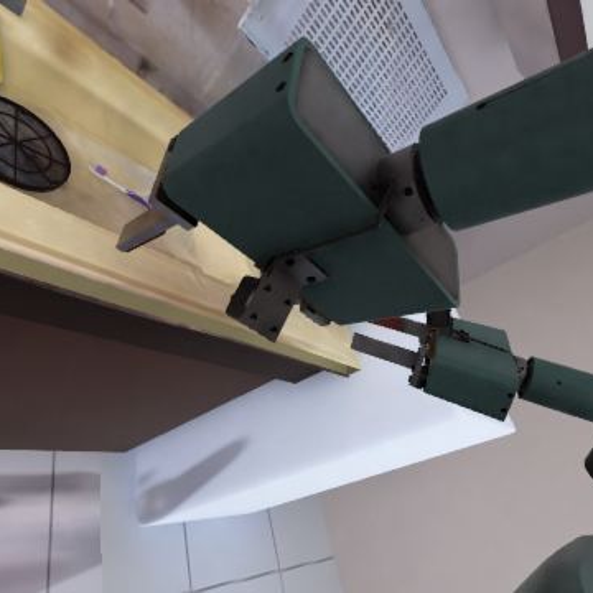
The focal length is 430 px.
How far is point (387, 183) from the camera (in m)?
0.18
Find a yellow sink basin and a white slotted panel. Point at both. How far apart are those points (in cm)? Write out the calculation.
Yellow sink basin: pixel (38, 81), depth ≈ 70.9 cm
White slotted panel: pixel (270, 25), depth ≈ 72.8 cm
Difference across the image ≈ 39.5 cm
Depth difference = 72.8 - 70.9 = 1.9 cm
Straight-line distance = √(difference across the image² + depth difference²) = √(39.5² + 1.9²) = 39.5 cm
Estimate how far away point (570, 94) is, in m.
0.14
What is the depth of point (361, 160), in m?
0.18
